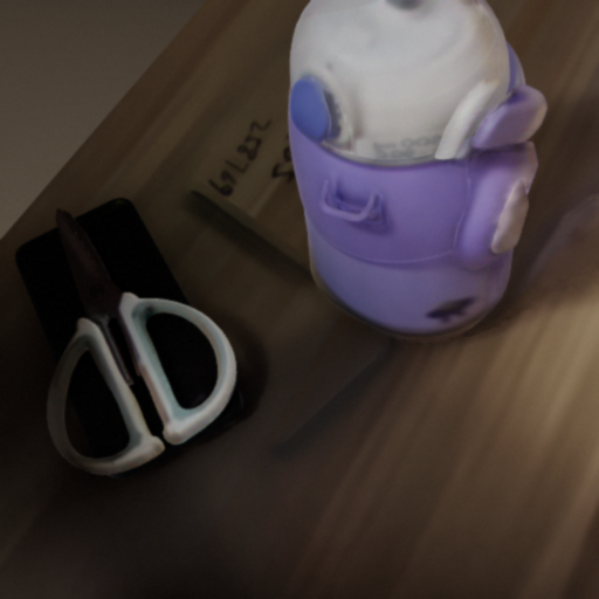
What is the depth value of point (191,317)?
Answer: Roughly 38.9 centimeters.
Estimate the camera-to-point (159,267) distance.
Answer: Roughly 42.4 centimeters.
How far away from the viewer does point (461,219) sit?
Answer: Roughly 30.3 centimeters.
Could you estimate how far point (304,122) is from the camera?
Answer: Roughly 28.4 centimeters.
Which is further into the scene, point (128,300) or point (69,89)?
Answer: Point (69,89).
